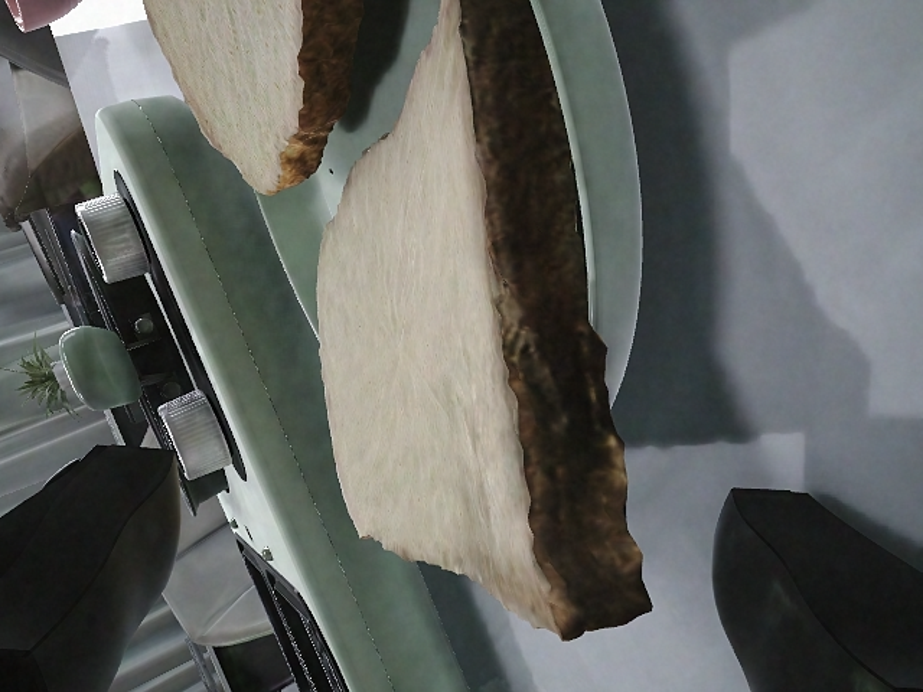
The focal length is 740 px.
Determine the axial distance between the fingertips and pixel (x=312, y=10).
53 millimeters

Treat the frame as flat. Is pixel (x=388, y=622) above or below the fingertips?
below

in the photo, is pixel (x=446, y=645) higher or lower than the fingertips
lower

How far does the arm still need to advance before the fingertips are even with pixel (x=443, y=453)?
30 millimeters

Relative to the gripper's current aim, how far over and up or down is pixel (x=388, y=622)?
left by 24 millimeters / down by 124 millimeters

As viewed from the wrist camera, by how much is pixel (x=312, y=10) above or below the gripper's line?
up by 80 millimeters

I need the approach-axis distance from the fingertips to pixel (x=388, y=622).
112 millimeters

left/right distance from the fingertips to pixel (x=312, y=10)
left by 26 millimeters

